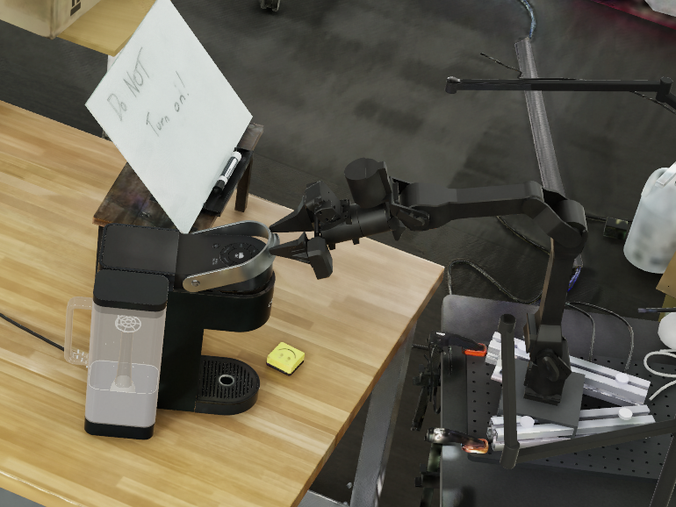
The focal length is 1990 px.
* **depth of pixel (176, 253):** 3.30 meters.
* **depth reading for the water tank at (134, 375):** 3.29 meters.
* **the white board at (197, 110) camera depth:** 3.66 meters.
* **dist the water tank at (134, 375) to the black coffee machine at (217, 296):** 0.19 meters.
